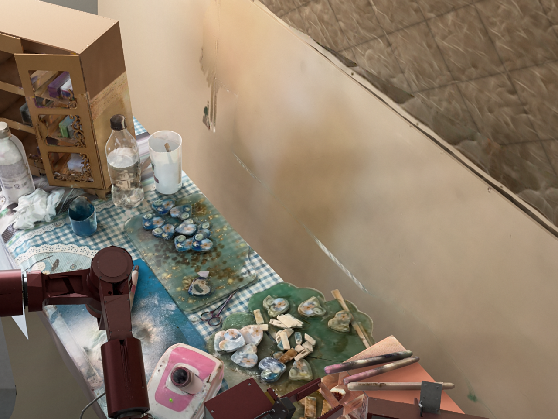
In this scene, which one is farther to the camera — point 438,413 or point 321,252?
point 321,252

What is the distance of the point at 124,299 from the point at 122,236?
0.530 meters

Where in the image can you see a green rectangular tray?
(233, 264)

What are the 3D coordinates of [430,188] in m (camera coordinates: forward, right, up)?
(1.406, 0.289, 0.040)

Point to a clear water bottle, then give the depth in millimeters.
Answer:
(126,176), 1615 millimeters

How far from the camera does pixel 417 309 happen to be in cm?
153.7

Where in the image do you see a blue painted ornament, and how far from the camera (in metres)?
(156, 222), 1.648 metres

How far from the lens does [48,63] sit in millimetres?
1438

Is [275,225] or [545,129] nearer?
[545,129]

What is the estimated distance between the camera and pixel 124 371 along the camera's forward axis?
41.39 inches

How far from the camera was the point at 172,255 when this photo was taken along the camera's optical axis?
1.586 metres

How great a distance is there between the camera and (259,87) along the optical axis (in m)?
1.823

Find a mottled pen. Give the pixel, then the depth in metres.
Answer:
(337, 369), 1.098 metres

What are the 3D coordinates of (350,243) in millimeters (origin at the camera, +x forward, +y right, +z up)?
(1678, 163, -78)

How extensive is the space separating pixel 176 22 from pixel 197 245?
0.803m

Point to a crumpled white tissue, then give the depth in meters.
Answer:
[46, 206], 1.640 meters

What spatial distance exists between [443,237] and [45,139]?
2.931 ft

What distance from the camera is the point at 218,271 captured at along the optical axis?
155.5 cm

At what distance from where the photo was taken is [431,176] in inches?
54.90

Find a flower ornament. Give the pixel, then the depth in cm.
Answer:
(314, 309), 147.8 cm

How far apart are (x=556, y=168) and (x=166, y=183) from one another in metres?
0.883

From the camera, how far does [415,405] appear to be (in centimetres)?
97.3
